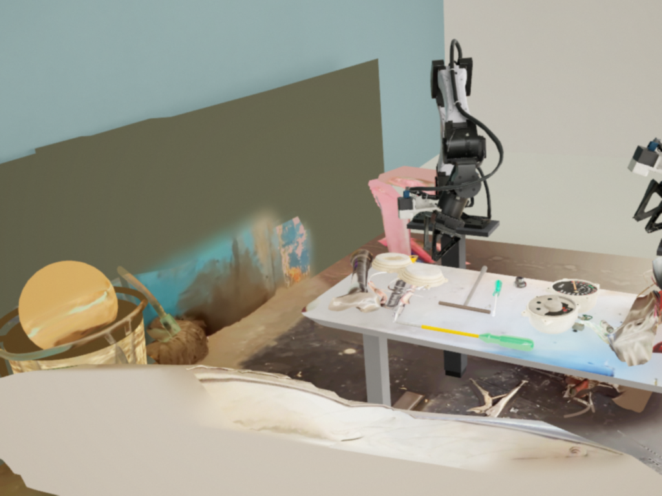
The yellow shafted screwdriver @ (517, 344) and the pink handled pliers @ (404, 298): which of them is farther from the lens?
pink handled pliers
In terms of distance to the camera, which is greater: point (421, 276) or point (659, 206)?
point (421, 276)
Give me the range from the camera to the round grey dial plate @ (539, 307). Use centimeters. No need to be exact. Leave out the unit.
145
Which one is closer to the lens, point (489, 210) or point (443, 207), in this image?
point (443, 207)
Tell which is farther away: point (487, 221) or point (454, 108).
point (487, 221)
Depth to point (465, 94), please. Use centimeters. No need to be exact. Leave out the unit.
168
